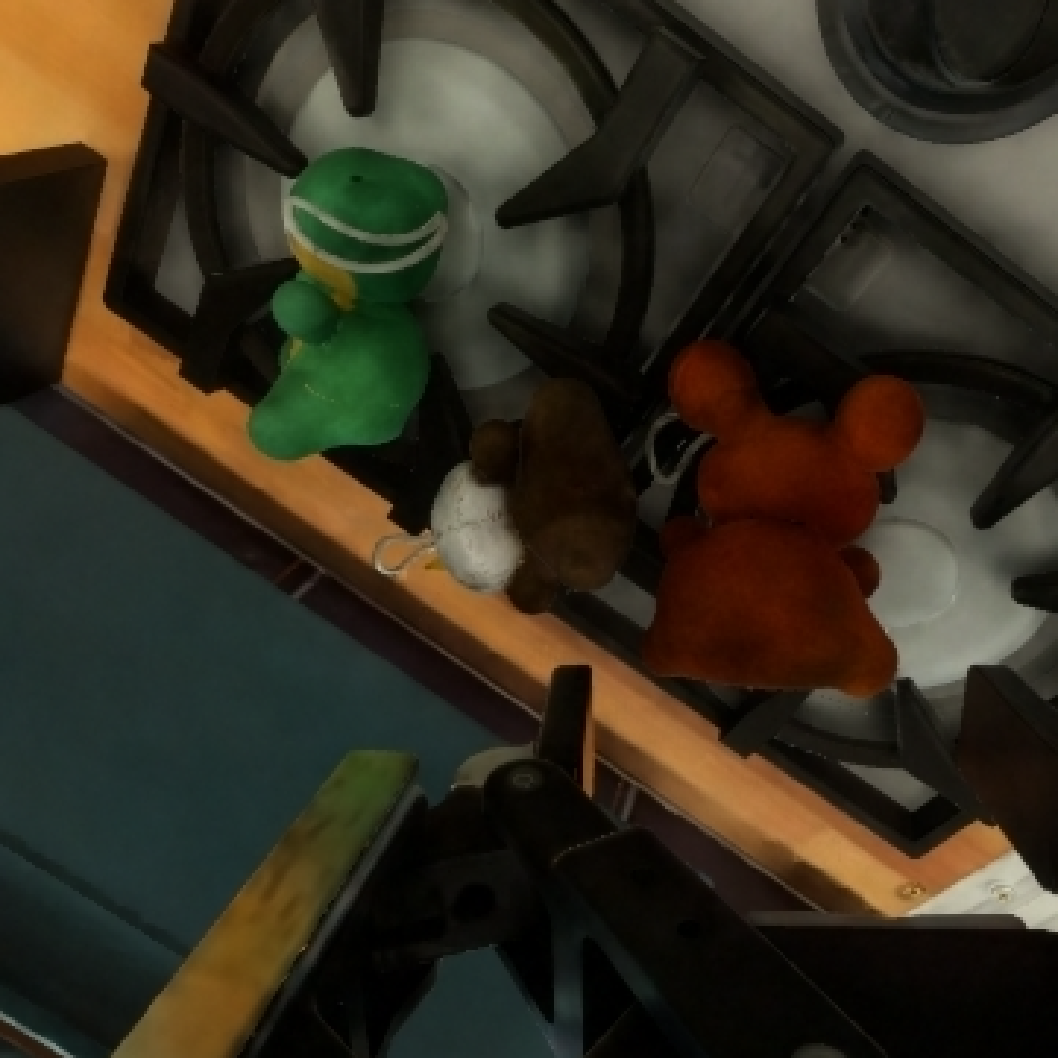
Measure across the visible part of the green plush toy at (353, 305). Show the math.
Real size ≈ 6.2 cm
Endpoints: (329, 447), (380, 152)
Size in the image = √((380 - 329)² + (447 - 152)²) = 299 px
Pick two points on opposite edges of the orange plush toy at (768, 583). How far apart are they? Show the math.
Real size ≈ 5.7 cm
Endpoints: (757, 688), (787, 416)
Size in the image = √((787 - 757)² + (688 - 416)²) = 274 px
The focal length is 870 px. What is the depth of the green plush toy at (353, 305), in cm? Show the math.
Distance = focal length · real size / size in the image = 870 · 6.2 / 299 = 18.0 cm
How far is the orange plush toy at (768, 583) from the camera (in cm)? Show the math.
Distance = focal length · real size / size in the image = 870 · 5.7 / 274 = 18.1 cm
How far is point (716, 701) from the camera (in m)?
0.248
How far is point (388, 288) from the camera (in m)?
0.182
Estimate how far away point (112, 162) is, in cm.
24.1
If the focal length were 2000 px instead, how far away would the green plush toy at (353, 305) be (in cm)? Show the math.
Distance = focal length · real size / size in the image = 2000 · 6.2 / 299 = 41.5 cm
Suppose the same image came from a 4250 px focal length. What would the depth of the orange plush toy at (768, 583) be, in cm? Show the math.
Distance = focal length · real size / size in the image = 4250 · 5.7 / 274 = 88.4 cm
